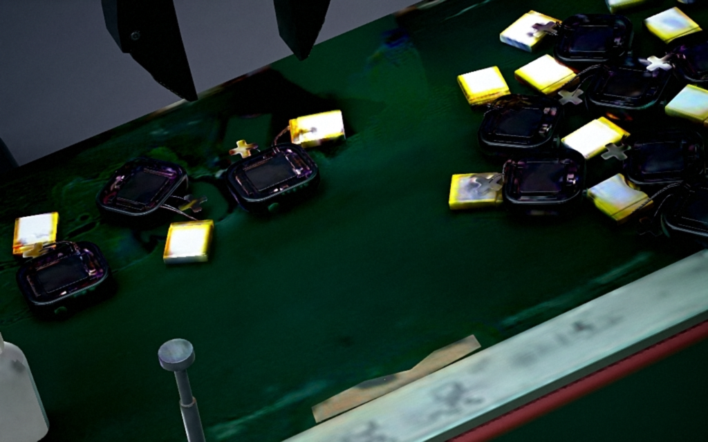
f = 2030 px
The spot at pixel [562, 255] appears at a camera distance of 101.5 centimeters.
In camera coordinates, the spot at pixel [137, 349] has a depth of 101.1 centimeters.
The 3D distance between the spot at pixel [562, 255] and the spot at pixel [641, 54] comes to 17.1 centimeters.
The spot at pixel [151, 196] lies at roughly 108.8 centimeters from the camera.
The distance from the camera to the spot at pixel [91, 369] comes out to 100.5 centimeters.
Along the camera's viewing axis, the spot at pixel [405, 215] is 105.8 centimeters out.
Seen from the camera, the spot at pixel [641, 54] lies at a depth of 113.3 centimeters.
